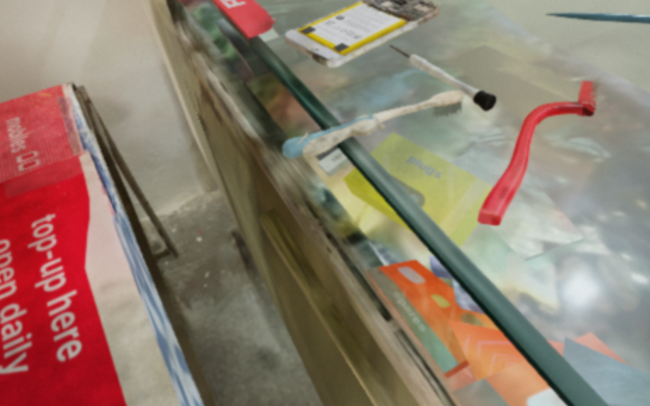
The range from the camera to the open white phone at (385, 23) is 47.4 cm.
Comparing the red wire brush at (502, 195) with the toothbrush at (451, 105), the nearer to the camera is the red wire brush.
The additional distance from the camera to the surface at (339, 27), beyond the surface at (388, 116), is 10.8 cm.
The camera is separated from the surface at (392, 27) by 46.7 cm.
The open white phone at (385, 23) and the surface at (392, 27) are 1.1 cm apart.
